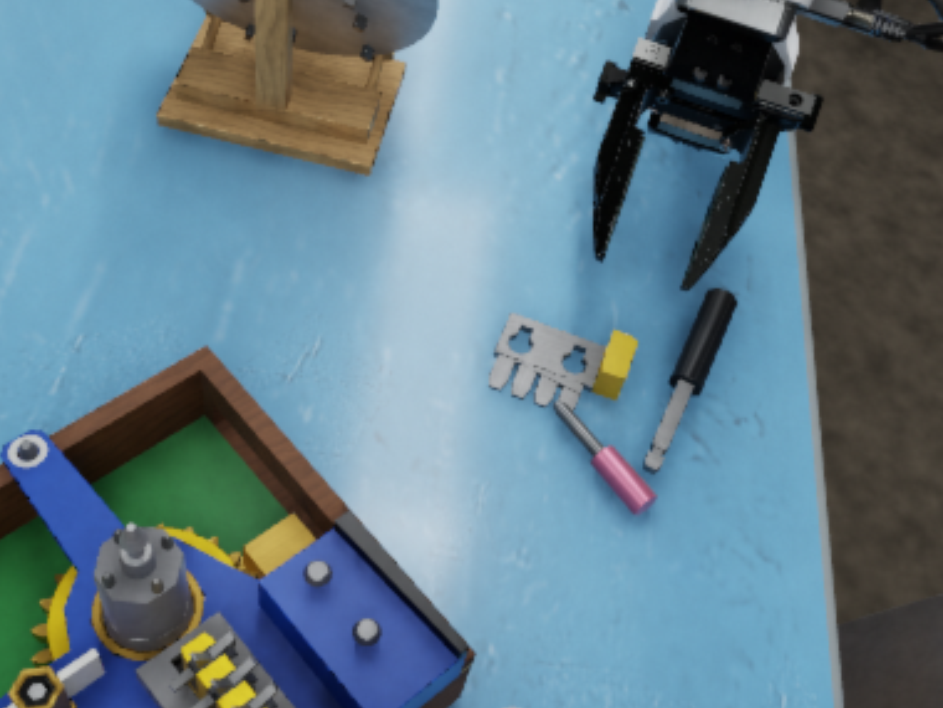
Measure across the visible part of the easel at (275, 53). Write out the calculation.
True size ≈ 9.6 cm
Endpoints: (201, 28), (396, 96)
Apparent size = √((396 - 201)² + (96 - 28)²) = 207 px
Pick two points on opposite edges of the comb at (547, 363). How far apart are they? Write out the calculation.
True size ≈ 5.7 cm
Endpoints: (494, 354), (627, 377)
Apparent size = √((627 - 494)² + (377 - 354)²) = 135 px
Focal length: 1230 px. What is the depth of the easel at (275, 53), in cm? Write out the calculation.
Distance from the camera = focal length · true size / apparent size = 1230 · 9.6 / 207 = 57.0 cm
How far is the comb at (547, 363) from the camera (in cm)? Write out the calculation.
Distance from the camera = focal length · true size / apparent size = 1230 · 5.7 / 135 = 51.9 cm
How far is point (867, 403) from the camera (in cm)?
151.3
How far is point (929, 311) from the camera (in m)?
1.612
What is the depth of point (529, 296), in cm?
53.8
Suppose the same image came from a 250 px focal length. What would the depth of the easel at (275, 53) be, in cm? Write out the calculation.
Distance from the camera = focal length · true size / apparent size = 250 · 9.6 / 207 = 11.6 cm
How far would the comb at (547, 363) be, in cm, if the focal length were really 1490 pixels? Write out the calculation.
Distance from the camera = focal length · true size / apparent size = 1490 · 5.7 / 135 = 62.9 cm
